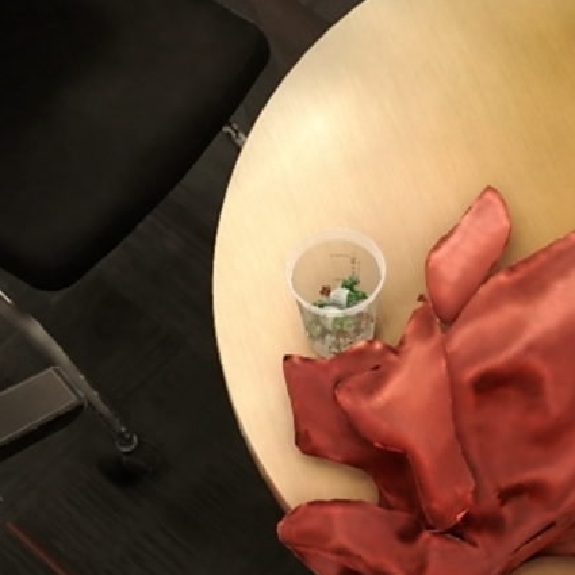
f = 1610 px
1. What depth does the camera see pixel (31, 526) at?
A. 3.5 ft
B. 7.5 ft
B.
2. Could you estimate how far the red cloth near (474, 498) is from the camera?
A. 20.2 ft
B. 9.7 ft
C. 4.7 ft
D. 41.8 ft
C.
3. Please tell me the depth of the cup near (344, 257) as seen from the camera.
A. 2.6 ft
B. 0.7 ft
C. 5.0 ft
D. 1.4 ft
C.
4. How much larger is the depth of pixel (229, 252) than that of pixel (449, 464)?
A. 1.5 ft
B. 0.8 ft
B.
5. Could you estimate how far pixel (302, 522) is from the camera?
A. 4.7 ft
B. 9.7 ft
A.
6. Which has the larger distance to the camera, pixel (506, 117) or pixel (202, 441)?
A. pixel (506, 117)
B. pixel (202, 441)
B.
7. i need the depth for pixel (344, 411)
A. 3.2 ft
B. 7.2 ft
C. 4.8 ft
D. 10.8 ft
C.
